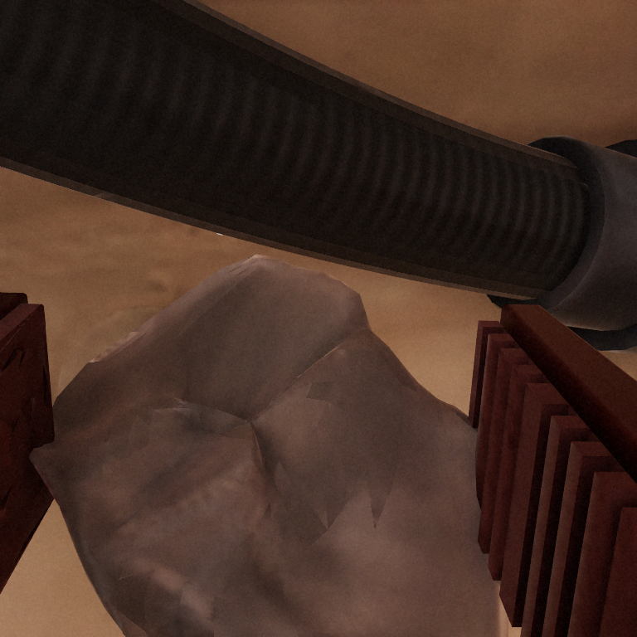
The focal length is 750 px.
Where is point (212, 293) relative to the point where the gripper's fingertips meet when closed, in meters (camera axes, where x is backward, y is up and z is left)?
(-0.007, 0.012, 0.007)

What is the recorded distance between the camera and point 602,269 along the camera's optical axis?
0.548 feet

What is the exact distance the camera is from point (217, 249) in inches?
9.15

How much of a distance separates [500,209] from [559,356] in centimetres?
9.7

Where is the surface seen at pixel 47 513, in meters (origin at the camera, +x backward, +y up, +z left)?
(-0.211, -0.055, 0.076)

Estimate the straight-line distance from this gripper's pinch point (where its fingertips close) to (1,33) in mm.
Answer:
57

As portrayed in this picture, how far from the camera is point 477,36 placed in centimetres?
17.5

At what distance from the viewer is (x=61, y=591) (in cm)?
20.5

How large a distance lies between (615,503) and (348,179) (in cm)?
9.5

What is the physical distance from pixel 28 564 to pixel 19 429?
0.525ft

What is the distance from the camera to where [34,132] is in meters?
0.10

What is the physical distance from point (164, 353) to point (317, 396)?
21 mm

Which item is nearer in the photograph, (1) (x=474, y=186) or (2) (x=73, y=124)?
(2) (x=73, y=124)

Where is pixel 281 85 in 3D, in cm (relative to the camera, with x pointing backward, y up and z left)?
(-12.2, 3.8, 0.6)

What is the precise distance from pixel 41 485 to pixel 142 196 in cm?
5.9

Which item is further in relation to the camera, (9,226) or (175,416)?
(9,226)

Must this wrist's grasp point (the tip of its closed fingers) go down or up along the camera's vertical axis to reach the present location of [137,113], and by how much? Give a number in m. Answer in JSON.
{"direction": "up", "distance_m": 0.038}

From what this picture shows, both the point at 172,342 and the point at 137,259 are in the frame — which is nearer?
the point at 172,342

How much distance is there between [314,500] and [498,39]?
14.4 cm

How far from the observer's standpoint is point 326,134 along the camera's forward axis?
0.13m

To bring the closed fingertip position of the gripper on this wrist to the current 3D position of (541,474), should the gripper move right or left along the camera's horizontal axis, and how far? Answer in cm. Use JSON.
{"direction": "right", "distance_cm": 2.2}

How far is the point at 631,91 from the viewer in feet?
0.67

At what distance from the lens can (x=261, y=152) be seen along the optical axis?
12.1 cm

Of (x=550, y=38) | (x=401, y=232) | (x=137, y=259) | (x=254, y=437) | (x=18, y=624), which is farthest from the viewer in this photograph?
(x=137, y=259)

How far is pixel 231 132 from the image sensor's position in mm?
116

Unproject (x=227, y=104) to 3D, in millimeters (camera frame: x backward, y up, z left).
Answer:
(-115, 33, 14)

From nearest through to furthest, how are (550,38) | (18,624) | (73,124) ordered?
(73,124) < (550,38) < (18,624)
